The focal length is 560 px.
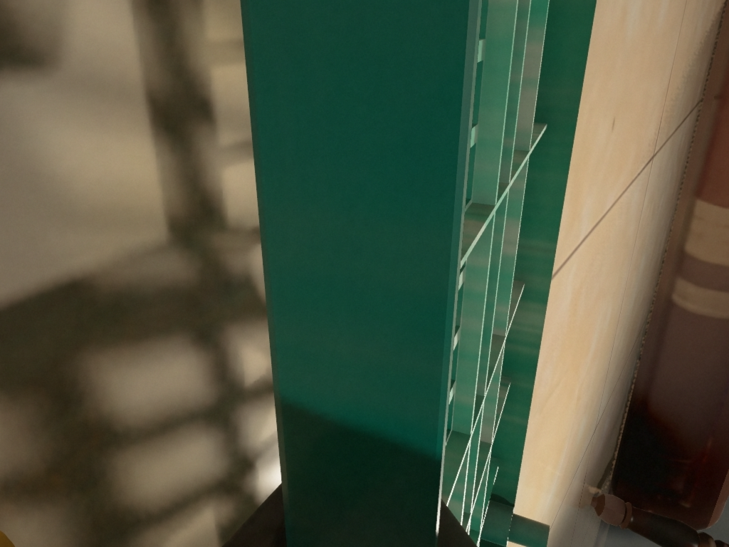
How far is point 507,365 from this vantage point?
0.313m

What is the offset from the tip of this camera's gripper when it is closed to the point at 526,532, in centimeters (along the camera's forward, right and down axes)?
(22.6, 9.8, 10.9)

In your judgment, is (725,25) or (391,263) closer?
(391,263)

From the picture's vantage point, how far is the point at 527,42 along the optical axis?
0.633 feet

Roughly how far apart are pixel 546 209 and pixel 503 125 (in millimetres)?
138

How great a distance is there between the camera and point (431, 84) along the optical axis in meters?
0.046

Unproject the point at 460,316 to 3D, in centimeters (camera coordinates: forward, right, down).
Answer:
(16.9, 2.9, 1.3)

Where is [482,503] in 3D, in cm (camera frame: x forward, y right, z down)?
(28.6, 6.0, 11.6)

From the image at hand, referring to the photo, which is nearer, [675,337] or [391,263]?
[391,263]

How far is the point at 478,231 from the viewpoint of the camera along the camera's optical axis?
0.442ft

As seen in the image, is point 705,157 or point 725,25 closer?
point 725,25

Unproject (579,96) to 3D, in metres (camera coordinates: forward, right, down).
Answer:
(0.245, 0.093, -0.077)

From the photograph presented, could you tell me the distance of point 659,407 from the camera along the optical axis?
1205mm

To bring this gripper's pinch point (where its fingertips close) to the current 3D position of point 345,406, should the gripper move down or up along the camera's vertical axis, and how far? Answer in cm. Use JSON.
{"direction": "up", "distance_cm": 2.9}

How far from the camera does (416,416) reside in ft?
0.200

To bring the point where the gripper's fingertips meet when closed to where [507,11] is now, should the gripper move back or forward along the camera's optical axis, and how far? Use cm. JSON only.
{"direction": "forward", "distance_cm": 2.4}

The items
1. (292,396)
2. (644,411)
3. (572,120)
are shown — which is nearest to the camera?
(292,396)

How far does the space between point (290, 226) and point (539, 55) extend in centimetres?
16.7

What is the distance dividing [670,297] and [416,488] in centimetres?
121.6

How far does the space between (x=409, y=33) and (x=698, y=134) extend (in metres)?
1.156

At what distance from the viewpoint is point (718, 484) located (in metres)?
1.218

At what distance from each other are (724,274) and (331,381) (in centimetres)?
119.1

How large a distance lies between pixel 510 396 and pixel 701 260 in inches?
36.40

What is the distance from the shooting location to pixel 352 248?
2.19 inches

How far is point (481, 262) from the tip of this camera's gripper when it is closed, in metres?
0.079

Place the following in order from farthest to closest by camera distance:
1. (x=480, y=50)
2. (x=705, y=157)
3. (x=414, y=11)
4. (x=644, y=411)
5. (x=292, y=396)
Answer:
(x=644, y=411) → (x=705, y=157) → (x=480, y=50) → (x=292, y=396) → (x=414, y=11)

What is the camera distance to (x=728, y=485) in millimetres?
1228
